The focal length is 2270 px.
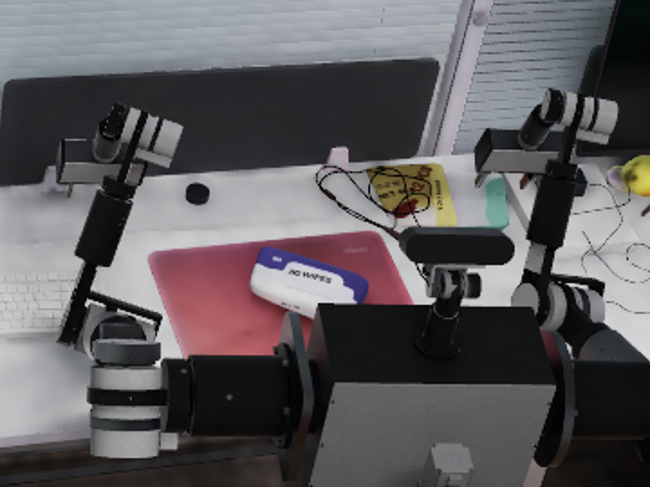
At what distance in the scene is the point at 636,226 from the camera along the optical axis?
4297 millimetres

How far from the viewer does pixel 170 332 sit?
387.9cm

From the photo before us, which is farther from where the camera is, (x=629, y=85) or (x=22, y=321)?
(x=629, y=85)

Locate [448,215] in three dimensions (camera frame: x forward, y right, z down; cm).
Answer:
(418.7, 22.8, -5.2)

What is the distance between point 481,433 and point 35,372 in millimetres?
840

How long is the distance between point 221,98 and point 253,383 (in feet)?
3.076

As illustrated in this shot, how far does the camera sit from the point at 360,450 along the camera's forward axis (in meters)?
3.294

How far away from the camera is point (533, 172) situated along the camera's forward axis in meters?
3.888

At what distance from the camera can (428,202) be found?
4194 mm

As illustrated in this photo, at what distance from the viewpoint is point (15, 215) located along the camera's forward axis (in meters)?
4.029

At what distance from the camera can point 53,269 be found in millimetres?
3944

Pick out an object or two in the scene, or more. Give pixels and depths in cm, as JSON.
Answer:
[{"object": "snack bag", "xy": [445, 213], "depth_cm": 419.0}, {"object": "yellow plush toy", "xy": [643, 175], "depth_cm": 432.1}]

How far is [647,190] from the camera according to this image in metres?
4.327

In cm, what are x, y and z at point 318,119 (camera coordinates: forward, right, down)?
(416.8, -1.2, -22.7)

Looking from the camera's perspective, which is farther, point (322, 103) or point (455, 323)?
point (322, 103)

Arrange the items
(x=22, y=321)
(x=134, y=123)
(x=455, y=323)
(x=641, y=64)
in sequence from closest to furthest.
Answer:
(x=455, y=323), (x=134, y=123), (x=22, y=321), (x=641, y=64)

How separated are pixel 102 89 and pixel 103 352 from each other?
85.8 cm

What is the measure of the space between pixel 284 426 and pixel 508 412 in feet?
1.064
